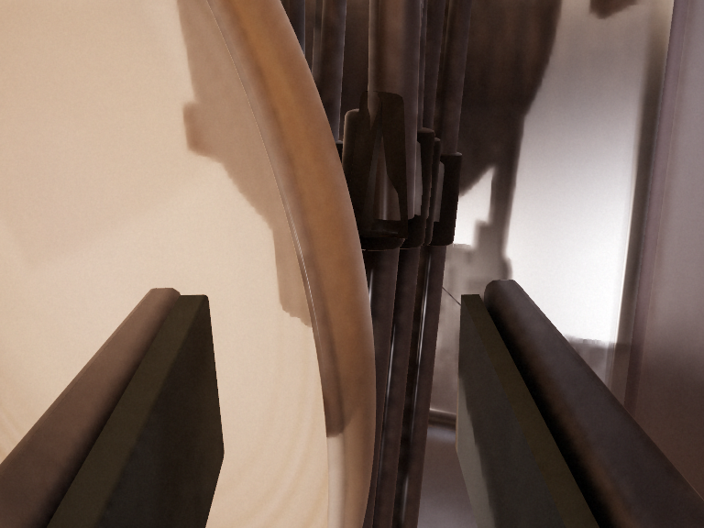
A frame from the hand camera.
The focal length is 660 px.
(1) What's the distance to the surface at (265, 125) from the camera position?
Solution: 6.1 centimetres
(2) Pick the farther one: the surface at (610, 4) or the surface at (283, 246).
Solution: the surface at (610, 4)
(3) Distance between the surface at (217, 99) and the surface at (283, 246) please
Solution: 2.4 centimetres
